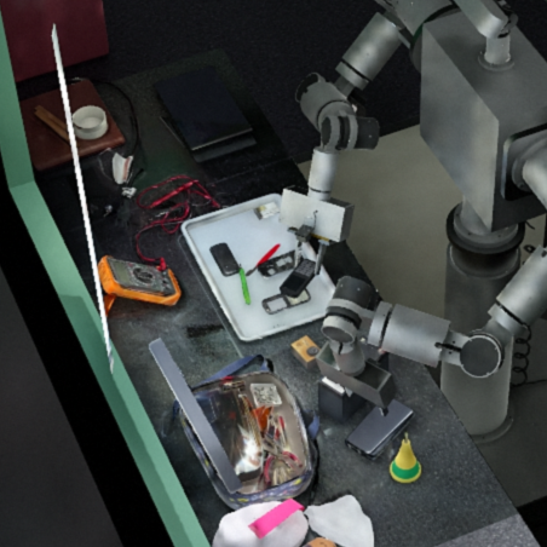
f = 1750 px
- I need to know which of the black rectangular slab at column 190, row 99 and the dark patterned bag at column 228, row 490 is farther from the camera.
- The black rectangular slab is the farther one.
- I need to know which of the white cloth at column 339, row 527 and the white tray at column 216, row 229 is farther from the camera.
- The white tray is the farther one.
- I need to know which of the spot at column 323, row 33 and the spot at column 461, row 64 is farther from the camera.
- The spot at column 323, row 33 is the farther one.
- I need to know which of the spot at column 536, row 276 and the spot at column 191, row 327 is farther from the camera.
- The spot at column 191, row 327 is the farther one.
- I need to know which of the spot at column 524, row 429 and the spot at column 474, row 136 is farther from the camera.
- The spot at column 524, row 429 is the farther one.
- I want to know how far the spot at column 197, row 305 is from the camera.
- Approximately 3.75 m.
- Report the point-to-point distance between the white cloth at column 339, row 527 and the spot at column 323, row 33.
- Estimated: 1.48 m.
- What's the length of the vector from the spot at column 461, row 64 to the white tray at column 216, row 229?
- approx 0.79 m
